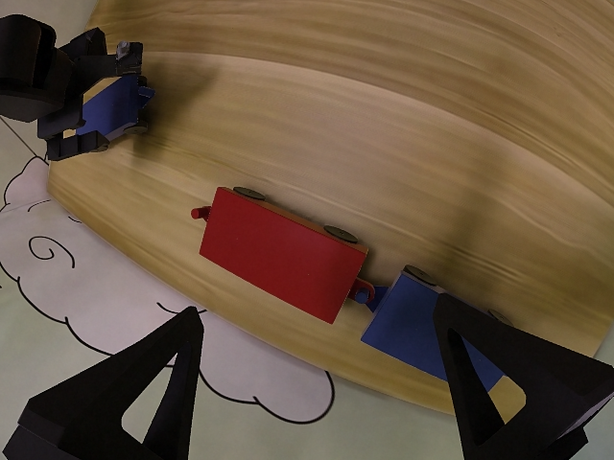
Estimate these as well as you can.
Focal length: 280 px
(1) Is the red toy carriage at pixel [268, 252] right of the gripper or left of it?
a. left
b. right
Solution: a
(2) In the image from the wrist camera, what shift lines the gripper up on the spot at [517, 116]?
a. 201 millimetres right; 79 millimetres down
b. 201 millimetres left; 79 millimetres down
c. 201 millimetres left; 79 millimetres up
d. 201 millimetres right; 79 millimetres up
Solution: d
(3) How far in front of the tool tip does the red toy carriage at pixel [268, 252] sit along the tool axis, ignoring sideways offset?
a. 80 millimetres
b. 131 millimetres
Solution: b
(4) Am I, at my fingertips, closer than 470 millimetres to the spot at [535, 10]?
a. No
b. Yes
Solution: b
